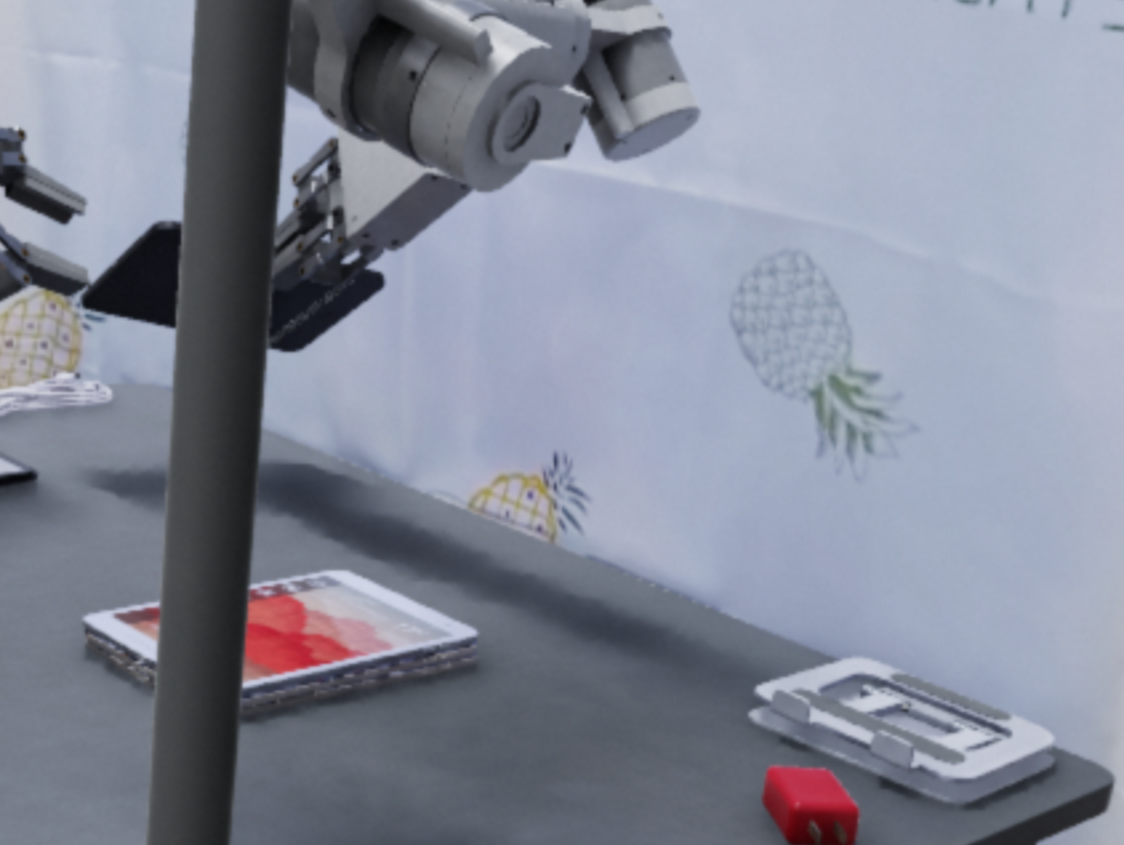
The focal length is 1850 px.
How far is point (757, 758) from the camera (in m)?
1.015
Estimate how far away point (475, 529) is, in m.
1.381
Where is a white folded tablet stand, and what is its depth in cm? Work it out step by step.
Position in the image: (930, 747)
Opposite edges: (777, 679), (1027, 777)
Span in pixels = sqrt((1027 - 777)**2 + (777 - 679)**2) = 269 px
Actual span ~ 14.7 cm
Distance from the camera = focal length * actual span / span in pixels = 1850 * 14.7 / 269 = 101.1 cm
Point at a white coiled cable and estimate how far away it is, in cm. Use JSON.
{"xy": [67, 395], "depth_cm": 161.6}
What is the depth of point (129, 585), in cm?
119.4
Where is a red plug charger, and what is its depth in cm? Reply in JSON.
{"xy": [803, 803], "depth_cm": 90.5}
